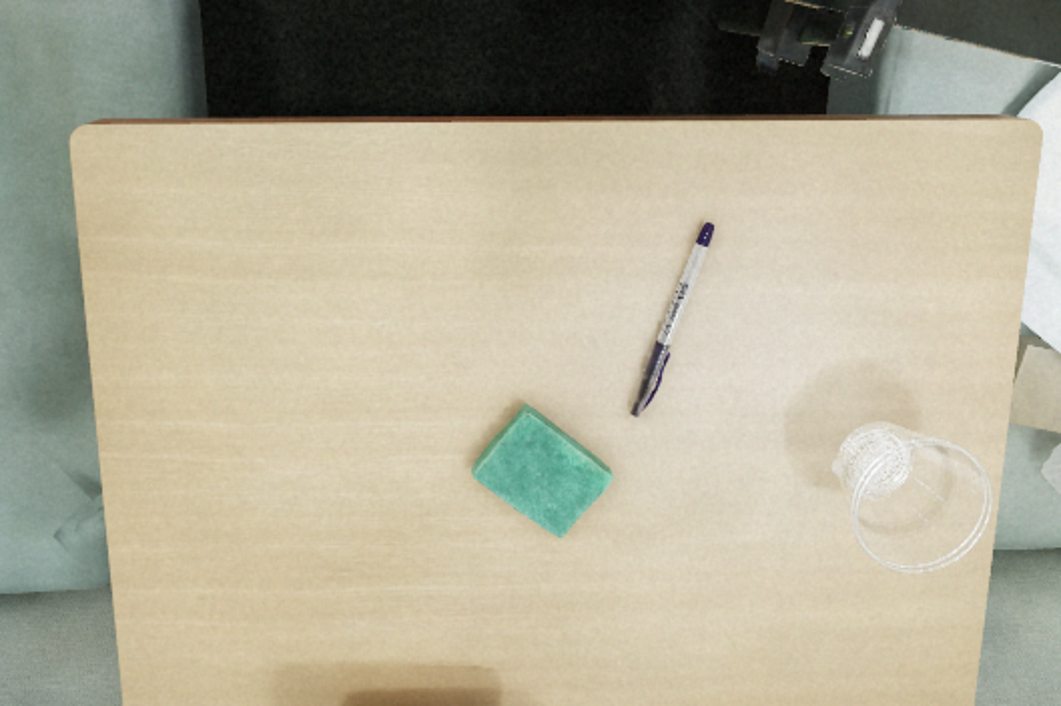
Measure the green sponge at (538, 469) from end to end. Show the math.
True size ≈ 8.3 cm
Opposite edges: (495, 436), (587, 507)
Size in pixels = √((587 − 495)² + (507 − 436)²) = 116 px
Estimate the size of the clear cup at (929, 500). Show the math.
True size ≈ 9.5 cm
Opposite edges: (871, 559), (974, 456)
Size in pixels = √((974 − 871)² + (559 − 456)²) = 146 px
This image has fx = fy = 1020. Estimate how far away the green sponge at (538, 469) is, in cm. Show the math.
Depth = focal length × true size ÷ size in pixels = 1020 × 8.3 ÷ 116 = 73.0 cm
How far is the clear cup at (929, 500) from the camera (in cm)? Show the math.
Depth = focal length × true size ÷ size in pixels = 1020 × 9.5 ÷ 146 = 66.4 cm
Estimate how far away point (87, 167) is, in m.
0.646
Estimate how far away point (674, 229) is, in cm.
69.2
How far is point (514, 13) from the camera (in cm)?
137.4
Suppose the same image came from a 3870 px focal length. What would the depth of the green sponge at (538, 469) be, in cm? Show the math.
Depth = focal length × true size ÷ size in pixels = 3870 × 8.3 ÷ 116 = 276.9 cm
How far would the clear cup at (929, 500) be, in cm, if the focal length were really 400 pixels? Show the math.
Depth = focal length × true size ÷ size in pixels = 400 × 9.5 ÷ 146 = 26.0 cm
